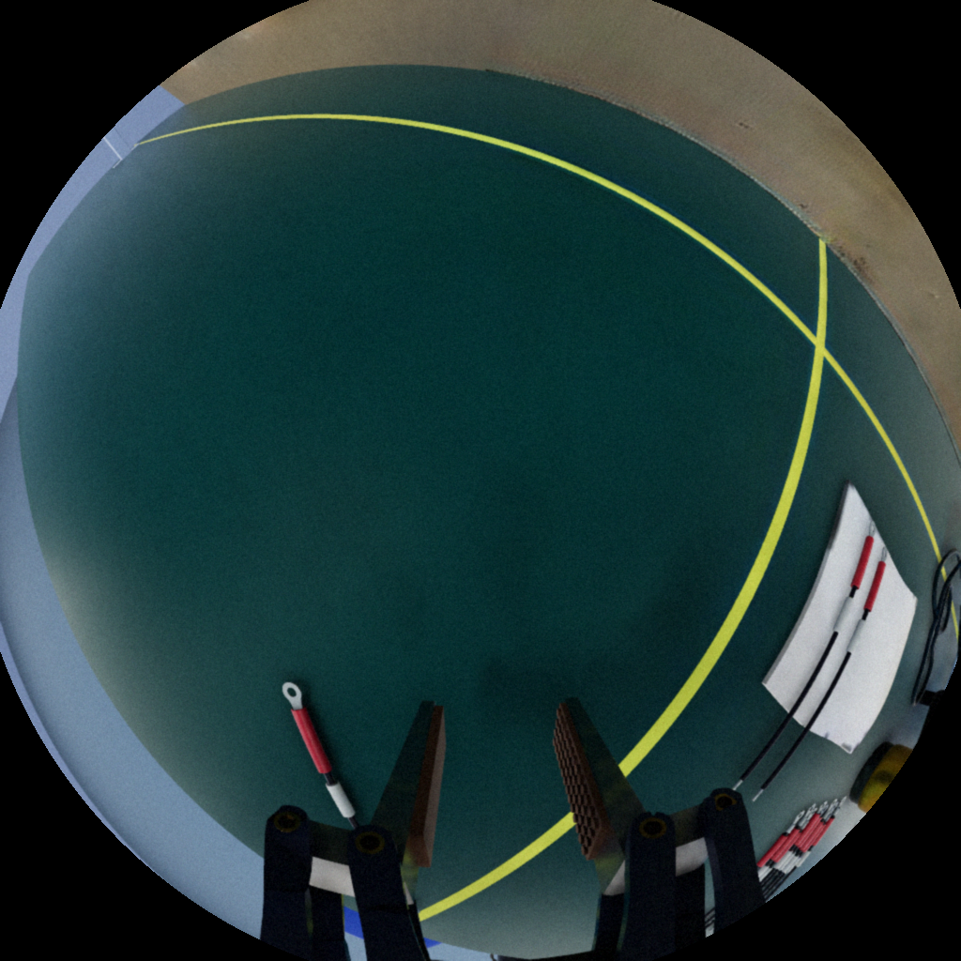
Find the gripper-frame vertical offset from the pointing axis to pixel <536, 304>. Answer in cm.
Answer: The gripper should go 17.3 cm up.
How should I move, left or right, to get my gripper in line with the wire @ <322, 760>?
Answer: From what I can see, left.
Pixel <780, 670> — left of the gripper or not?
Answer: No
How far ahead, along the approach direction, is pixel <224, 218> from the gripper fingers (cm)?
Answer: About 9.0 cm, forward only.
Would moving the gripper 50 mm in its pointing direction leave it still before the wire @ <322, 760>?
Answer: No
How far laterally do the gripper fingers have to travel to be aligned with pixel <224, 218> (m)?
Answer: Looks like 0.228 m to the left.
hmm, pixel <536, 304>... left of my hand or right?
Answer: From what I can see, right.
